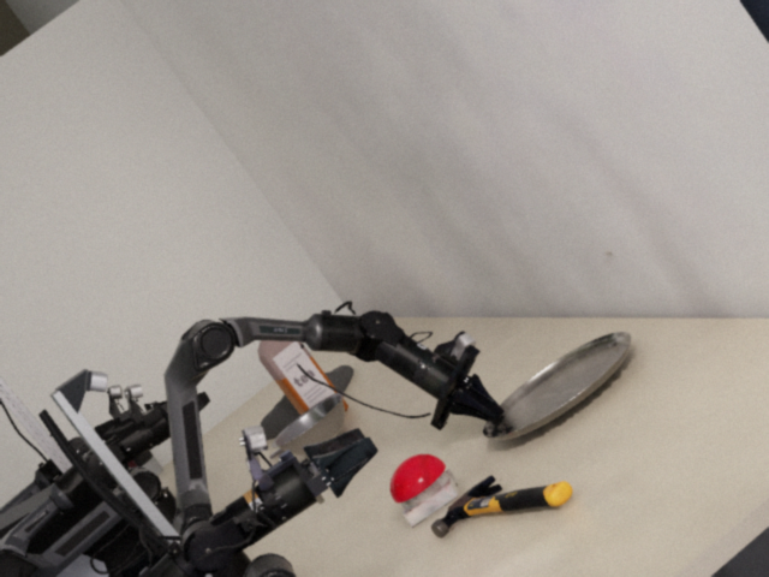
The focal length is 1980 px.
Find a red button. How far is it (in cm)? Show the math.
Pixel: (422, 499)
Opposite edges: (404, 460), (438, 509)
Apparent span = √((438 - 404)² + (509 - 460)²) = 60 px
True span ≈ 8.7 cm
Distance = focal length · true span / apparent span = 1980 · 8.7 / 60 = 287.1 cm
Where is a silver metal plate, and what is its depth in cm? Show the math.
Pixel: (589, 364)
Opposite edges: (485, 436), (630, 339)
Apparent span = √((630 - 485)² + (436 - 339)²) = 174 px
True span ≈ 25.7 cm
Distance = focal length · true span / apparent span = 1980 · 25.7 / 174 = 292.4 cm
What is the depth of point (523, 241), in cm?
330.7
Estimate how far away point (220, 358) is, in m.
2.936
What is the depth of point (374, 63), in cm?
335.3
